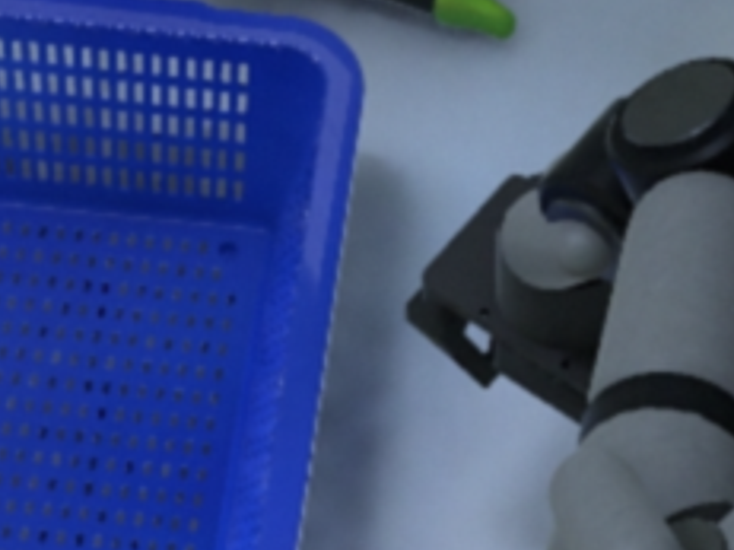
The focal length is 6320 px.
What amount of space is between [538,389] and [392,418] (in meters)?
0.201

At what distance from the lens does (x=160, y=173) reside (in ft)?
8.938

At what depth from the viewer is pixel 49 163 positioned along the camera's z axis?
2729mm

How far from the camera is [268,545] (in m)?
2.536

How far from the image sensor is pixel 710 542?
2104 mm

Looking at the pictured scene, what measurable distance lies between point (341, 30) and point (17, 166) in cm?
16.6

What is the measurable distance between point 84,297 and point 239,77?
0.440 ft

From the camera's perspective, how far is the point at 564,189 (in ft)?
7.824

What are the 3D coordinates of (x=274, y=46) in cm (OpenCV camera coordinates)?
(-3.9, -9.6, 266.4)

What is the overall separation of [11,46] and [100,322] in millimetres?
126

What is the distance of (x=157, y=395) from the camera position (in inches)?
106.34

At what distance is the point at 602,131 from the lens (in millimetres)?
2393

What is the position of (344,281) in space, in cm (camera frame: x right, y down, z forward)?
(-1.0, 0.3, 273.0)

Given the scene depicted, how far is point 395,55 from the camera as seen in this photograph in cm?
279.1

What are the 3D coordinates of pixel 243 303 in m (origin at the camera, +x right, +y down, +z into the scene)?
(-0.053, 0.012, 2.717)

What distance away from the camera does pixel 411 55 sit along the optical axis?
9.157ft

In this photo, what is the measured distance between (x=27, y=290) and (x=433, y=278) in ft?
0.920
